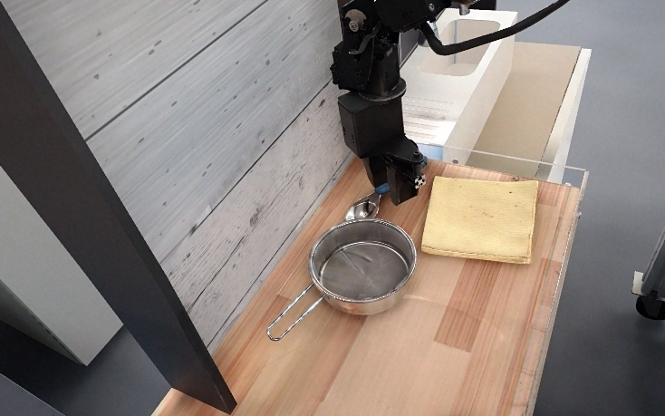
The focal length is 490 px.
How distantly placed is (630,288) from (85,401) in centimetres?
111.7

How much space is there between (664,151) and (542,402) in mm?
777

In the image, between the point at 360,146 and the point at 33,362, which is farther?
the point at 33,362

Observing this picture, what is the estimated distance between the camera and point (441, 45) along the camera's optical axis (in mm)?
308

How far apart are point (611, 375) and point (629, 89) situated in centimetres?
94.7

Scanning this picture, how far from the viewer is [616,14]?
1786 millimetres

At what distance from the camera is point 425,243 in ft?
1.535

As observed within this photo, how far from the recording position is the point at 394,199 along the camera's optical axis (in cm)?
44.2

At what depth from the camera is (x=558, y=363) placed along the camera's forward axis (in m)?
0.904

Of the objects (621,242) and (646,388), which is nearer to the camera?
(646,388)

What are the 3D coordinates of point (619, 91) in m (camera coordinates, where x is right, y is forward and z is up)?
(0.840, 1.455, 0.340)

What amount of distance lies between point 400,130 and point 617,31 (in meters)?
1.670

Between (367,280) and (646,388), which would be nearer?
(367,280)

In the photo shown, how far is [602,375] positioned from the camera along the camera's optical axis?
87.7 centimetres

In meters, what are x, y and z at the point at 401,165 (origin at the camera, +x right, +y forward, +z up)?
(0.058, 0.410, 0.035)

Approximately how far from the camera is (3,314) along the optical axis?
41.18 inches

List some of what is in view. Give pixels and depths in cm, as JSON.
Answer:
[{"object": "beige rectangular panel", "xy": [555, 145], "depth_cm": 66.9}, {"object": "folded yellow cloth", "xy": [457, 203], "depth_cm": 50.4}, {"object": "silver metal pot", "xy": [355, 285], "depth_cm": 45.6}]

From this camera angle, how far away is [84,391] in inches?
39.74
